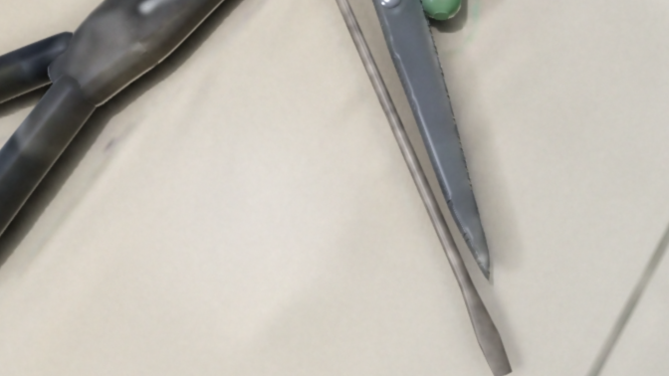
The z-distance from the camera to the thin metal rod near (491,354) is 9.8 centimeters.
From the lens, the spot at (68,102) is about 11.4 centimeters away.
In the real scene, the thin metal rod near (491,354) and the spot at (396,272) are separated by 2.7 centimeters, point to point.
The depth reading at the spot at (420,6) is 11.3 centimeters.
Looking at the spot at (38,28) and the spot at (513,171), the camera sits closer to the spot at (513,171).
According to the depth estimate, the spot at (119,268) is 11.4 centimeters from the camera.
